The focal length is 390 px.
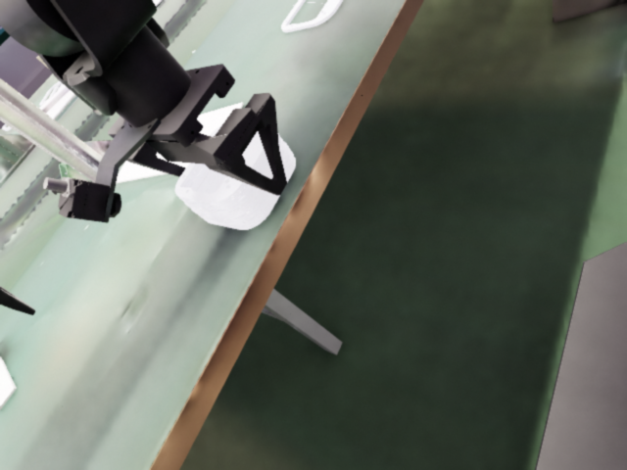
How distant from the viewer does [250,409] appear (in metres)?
1.125

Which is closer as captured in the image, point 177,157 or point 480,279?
point 177,157

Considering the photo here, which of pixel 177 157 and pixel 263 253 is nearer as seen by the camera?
pixel 177 157

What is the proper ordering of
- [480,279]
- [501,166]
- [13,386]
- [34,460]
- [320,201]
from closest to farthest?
[34,460]
[13,386]
[480,279]
[501,166]
[320,201]

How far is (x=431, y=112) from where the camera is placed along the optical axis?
56.03 inches

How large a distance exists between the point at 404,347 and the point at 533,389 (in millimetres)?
299

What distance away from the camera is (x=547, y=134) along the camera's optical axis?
114.3cm

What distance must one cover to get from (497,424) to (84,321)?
827mm

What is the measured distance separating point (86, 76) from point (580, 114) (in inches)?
51.41

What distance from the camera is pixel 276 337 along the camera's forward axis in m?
1.216

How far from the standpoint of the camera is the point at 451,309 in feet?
3.287

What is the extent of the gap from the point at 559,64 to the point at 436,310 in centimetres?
93.0

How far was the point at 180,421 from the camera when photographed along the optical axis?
10.40 inches

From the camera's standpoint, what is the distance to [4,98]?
1.448 feet

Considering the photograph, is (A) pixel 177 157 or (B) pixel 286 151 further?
(B) pixel 286 151

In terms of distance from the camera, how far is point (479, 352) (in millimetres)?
917

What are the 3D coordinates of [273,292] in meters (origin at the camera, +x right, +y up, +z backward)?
(-0.086, -0.125, -0.839)

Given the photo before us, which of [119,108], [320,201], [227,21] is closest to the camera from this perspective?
[119,108]

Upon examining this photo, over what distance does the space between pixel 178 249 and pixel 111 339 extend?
0.320 ft

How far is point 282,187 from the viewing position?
323 mm

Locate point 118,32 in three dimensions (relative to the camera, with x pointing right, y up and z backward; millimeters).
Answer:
(-113, 117, -223)

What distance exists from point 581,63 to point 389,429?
4.090ft

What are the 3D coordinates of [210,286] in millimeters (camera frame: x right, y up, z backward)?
(-85, -42, -318)
